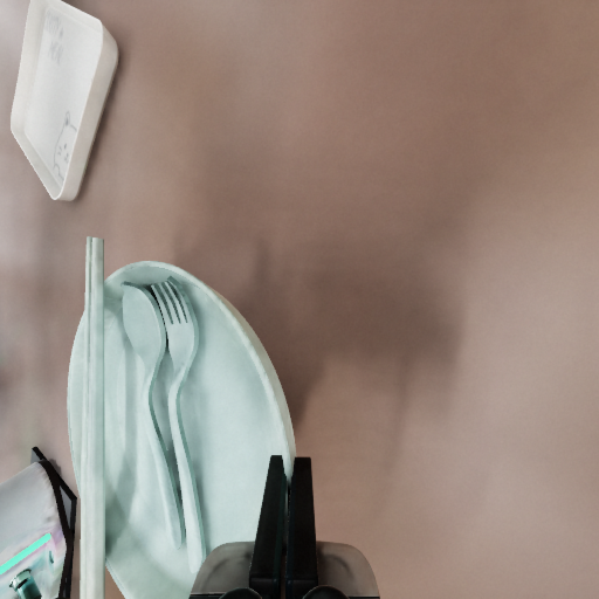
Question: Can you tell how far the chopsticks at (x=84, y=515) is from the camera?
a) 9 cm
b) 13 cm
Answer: b)

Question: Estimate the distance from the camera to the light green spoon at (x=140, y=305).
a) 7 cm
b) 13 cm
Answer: b)

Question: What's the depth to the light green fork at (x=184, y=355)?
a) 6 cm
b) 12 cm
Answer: b)

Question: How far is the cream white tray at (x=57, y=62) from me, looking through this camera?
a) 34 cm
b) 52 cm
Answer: a)

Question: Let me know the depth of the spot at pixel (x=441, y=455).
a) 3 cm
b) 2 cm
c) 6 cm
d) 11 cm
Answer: d)

